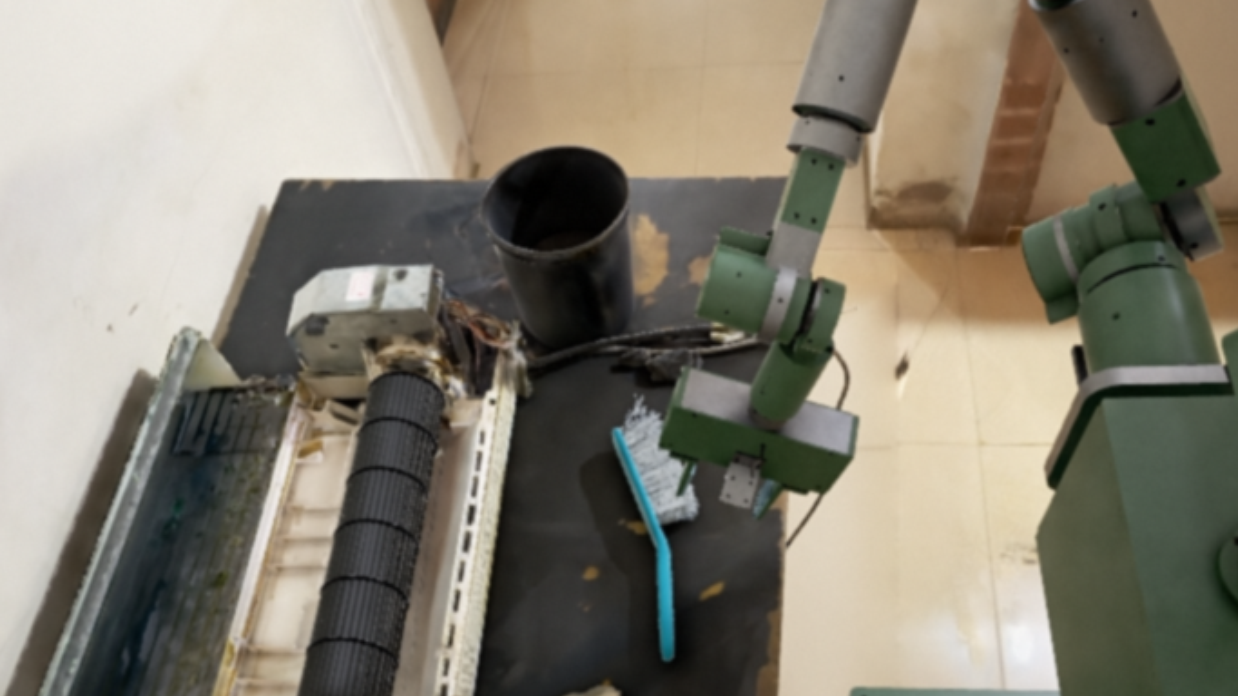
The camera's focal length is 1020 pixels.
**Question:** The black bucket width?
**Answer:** about 0.16 metres

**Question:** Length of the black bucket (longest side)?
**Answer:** about 0.24 metres

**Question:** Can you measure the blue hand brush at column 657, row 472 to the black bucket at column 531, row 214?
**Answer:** about 0.39 metres

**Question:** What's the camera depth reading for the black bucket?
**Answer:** about 1.32 metres

